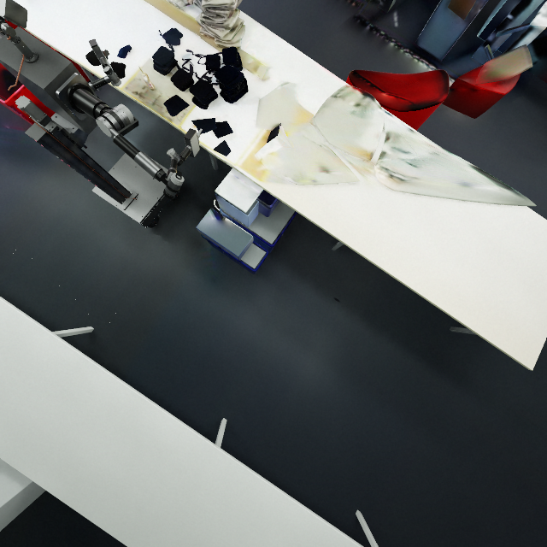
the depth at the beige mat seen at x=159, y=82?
roughly 1.75 metres
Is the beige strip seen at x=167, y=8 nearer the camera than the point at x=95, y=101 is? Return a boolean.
false
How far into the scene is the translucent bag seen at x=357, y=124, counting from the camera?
roughly 1.82 metres
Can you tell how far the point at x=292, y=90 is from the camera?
roughly 1.84 metres
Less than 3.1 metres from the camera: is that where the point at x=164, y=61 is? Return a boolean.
true
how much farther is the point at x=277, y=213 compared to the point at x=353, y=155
roughly 0.29 metres
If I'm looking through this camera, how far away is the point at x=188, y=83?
roughly 1.73 metres
